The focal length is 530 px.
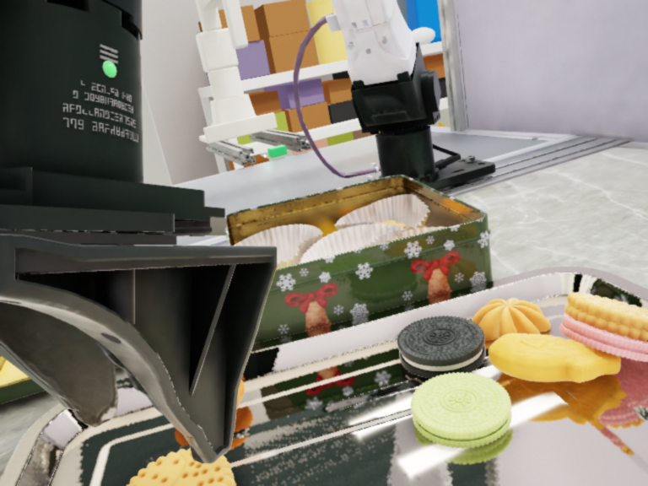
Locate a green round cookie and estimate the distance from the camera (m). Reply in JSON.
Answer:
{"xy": [472, 417], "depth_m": 0.228}

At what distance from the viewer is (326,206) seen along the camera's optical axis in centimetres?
48.5

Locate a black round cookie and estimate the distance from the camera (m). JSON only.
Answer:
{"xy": [448, 353], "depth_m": 0.270}

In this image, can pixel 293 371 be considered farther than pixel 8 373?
No

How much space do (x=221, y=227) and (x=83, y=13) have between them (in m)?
0.079

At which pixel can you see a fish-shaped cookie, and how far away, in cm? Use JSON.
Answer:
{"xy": [549, 353], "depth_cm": 24.3}

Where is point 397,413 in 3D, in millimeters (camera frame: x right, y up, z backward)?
(36, -82, -254)

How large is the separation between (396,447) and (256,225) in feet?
0.928

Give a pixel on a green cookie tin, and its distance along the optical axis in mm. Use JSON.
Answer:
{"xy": [332, 284], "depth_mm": 321}

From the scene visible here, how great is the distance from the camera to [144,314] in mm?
161

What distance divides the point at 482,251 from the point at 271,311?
0.139 metres

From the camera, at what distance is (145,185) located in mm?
161

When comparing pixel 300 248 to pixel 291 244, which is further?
pixel 291 244

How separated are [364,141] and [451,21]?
28.0cm

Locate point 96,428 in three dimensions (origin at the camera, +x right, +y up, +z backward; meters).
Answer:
(-0.125, -0.102, -0.288)

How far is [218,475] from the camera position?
0.220m

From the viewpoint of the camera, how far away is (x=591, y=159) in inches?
24.65

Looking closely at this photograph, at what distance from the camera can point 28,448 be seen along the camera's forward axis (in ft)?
0.865

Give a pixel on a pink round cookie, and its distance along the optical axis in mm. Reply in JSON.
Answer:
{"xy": [632, 346], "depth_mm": 237}

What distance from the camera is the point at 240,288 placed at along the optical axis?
19.4cm

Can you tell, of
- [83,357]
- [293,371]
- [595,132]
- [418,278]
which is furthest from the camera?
[595,132]

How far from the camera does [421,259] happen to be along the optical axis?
329 mm
